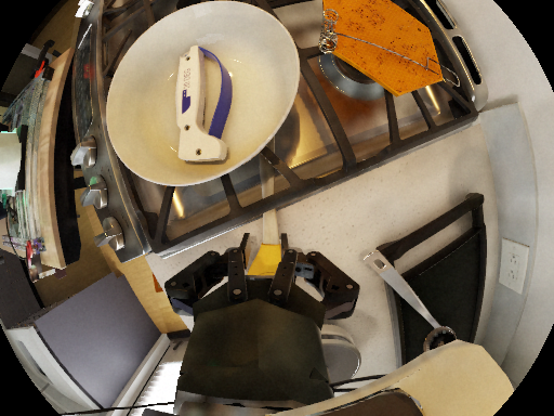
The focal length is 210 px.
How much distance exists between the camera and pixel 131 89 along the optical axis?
0.154m

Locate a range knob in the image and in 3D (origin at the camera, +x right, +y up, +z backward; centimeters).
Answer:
[117,235], at (-22.3, -3.9, -22.7)

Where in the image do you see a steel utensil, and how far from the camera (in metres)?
(447, 336), 0.235 metres

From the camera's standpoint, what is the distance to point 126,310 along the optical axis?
108.9 cm

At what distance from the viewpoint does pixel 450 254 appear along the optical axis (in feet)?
0.787

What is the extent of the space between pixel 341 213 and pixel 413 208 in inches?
4.54

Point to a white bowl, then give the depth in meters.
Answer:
(253, 66), 0.186 meters

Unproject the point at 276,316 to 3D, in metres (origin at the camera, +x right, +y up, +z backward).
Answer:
(0.000, -0.047, -0.081)

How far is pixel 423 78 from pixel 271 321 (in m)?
0.302

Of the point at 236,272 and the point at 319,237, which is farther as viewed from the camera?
the point at 319,237

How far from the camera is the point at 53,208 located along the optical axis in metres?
0.291

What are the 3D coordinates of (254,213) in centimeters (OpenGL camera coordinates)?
(-2.3, -0.6, -21.7)

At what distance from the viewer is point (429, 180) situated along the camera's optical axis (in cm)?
24.7

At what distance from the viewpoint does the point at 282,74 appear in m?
0.173

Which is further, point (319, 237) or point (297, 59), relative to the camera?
point (319, 237)

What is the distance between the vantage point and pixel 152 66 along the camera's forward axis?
16.1 centimetres

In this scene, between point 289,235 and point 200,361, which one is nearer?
point 200,361

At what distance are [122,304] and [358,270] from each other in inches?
62.90

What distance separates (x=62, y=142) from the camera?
1.030 feet

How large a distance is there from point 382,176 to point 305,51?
183mm
